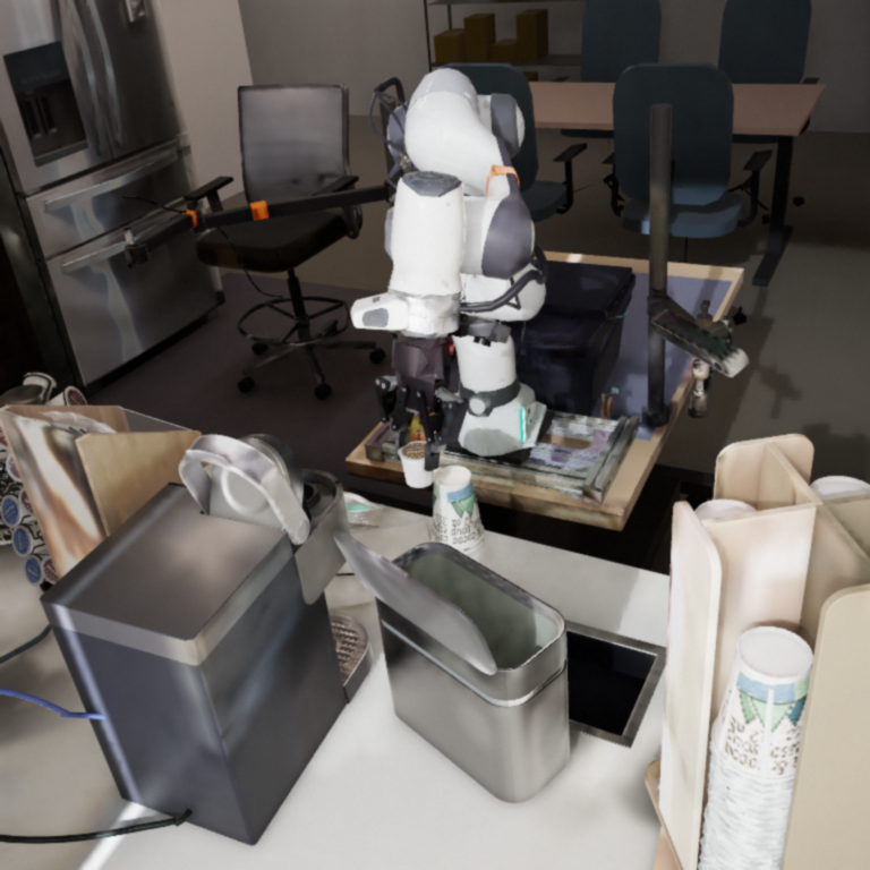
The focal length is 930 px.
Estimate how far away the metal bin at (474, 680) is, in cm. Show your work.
Actual size ≈ 34.2 cm
Edges: (342, 553), (568, 738)
Apparent size = √((568 − 342)² + (738 − 553)²) = 292 px
Distance = focal length × actual size ÷ apparent size = 930 × 34.2 ÷ 292 = 108.9 cm
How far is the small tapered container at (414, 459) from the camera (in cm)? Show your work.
Actual size ≈ 6.1 cm
Edges: (410, 442), (421, 487)
Apparent size = √((421 − 410)² + (487 − 442)²) = 46 px
Distance = focal length × actual size ÷ apparent size = 930 × 6.1 ÷ 46 = 123.3 cm
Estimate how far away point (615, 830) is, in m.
1.060
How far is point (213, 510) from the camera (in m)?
1.093
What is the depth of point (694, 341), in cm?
134.1
